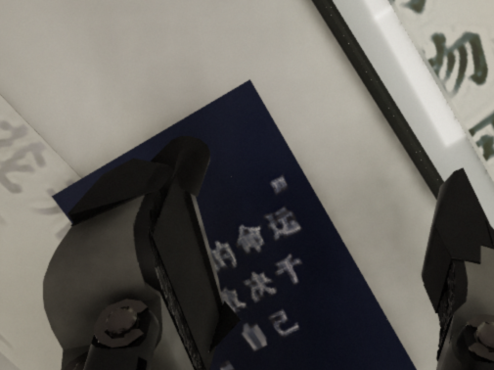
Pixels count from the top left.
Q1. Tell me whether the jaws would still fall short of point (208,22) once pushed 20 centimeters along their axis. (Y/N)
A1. N

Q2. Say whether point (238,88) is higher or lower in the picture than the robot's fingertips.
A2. higher

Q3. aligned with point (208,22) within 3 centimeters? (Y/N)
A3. N

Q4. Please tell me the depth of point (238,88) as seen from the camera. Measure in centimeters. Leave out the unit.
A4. 18.2

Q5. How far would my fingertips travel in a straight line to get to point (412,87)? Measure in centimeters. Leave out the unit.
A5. 6.6

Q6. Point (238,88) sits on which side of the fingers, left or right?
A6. left

